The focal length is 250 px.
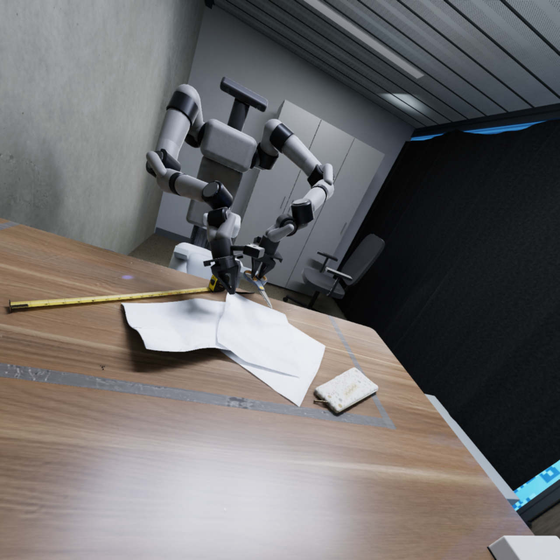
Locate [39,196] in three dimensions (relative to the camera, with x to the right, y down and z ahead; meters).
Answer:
(-1.047, -0.363, 1.085)

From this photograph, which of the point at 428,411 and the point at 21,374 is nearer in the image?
the point at 21,374

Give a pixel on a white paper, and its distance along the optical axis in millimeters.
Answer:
[253,336], 657 millimeters

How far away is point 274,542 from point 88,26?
5.809ft

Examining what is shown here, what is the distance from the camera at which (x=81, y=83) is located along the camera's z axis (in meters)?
1.115

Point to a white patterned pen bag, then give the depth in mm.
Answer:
(355,387), 623 mm

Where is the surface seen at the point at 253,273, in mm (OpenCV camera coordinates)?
(-83, -21, 784)

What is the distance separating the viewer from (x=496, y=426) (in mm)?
1478

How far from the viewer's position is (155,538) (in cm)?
27.6

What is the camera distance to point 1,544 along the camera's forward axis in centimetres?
23.4

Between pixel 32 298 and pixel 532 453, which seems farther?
pixel 532 453

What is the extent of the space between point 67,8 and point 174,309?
1.231 metres

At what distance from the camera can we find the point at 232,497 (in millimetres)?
337

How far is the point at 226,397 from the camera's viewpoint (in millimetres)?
470

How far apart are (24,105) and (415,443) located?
158.6 centimetres

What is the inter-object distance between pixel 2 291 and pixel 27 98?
2.800 feet

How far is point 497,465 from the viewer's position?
4.676 ft

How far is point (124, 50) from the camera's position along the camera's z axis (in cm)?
135.1

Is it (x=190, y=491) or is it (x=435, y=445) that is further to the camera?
(x=435, y=445)
